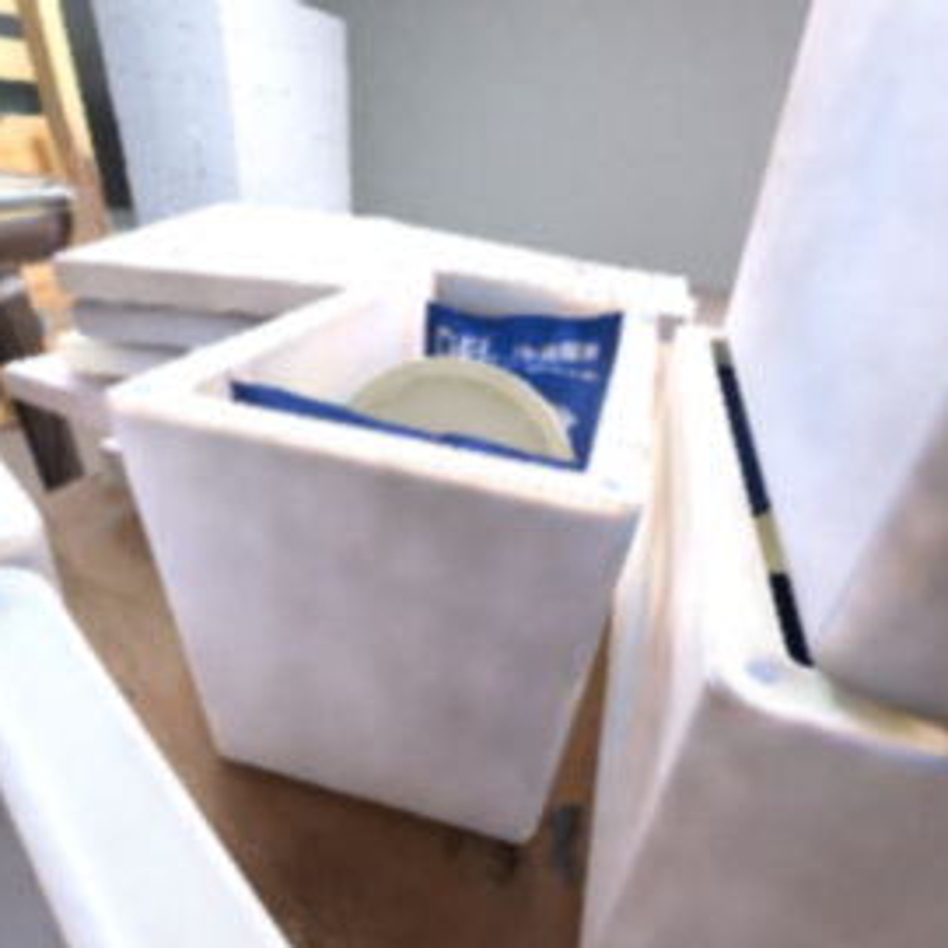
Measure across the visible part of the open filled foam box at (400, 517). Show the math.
Physical size ≈ 13.9 cm
Opposite edges: (116, 433), (618, 581)
Apparent size = √((618 - 116)² + (581 - 433)²) = 523 px
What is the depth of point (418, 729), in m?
0.20
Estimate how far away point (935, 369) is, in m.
0.08
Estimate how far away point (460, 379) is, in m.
0.24
